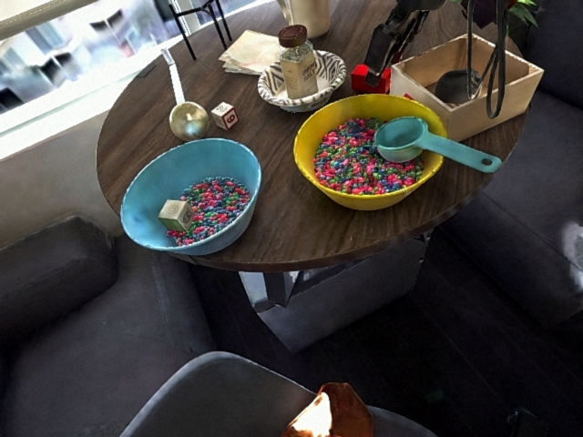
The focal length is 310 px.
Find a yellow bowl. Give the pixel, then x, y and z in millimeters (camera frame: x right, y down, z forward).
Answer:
[374,103], at (111, -154, 421)

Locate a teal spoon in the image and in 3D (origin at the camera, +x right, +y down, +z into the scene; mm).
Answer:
(393, 140), at (133, -101, 409)

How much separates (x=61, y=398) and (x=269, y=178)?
106.0 cm

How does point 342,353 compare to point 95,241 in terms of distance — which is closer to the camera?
point 95,241

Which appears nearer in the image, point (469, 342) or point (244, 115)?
point (244, 115)

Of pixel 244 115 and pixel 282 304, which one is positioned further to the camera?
pixel 282 304

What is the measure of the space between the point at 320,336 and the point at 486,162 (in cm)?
98.3

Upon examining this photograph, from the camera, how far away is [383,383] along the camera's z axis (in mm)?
1172

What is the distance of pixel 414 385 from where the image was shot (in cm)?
115.0

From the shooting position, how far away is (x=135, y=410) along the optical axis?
0.922 m

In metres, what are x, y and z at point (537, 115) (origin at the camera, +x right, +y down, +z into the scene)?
(0.976, -0.410, 1.247)

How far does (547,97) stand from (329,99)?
4.292 feet

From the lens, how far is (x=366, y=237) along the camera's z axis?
1.225 ft

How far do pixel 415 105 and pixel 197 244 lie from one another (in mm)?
311

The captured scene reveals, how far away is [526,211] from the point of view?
1.056 metres

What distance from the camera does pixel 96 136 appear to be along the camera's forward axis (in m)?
1.102

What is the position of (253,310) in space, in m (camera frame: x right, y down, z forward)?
(-0.172, 0.421, 1.435)

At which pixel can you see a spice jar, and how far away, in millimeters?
(302,83), 505 millimeters

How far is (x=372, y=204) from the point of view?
0.351 meters

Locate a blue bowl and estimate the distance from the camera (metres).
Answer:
[189, 158], 0.441 metres

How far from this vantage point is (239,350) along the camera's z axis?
1.345 metres
